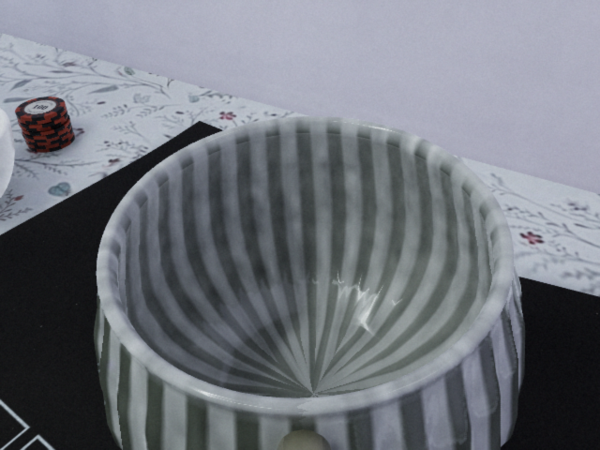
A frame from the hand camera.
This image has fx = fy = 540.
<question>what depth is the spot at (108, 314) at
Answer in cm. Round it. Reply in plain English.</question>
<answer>The spot at (108, 314) is at a depth of 10 cm.</answer>
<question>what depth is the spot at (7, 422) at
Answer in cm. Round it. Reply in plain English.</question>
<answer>The spot at (7, 422) is at a depth of 26 cm.</answer>
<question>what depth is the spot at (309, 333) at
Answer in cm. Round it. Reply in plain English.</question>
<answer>The spot at (309, 333) is at a depth of 18 cm.</answer>
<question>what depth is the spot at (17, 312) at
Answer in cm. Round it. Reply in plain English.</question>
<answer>The spot at (17, 312) is at a depth of 32 cm.</answer>
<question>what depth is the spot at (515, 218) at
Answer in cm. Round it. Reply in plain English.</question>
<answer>The spot at (515, 218) is at a depth of 38 cm.</answer>
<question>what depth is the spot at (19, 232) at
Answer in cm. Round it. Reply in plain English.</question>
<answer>The spot at (19, 232) is at a depth of 37 cm.</answer>
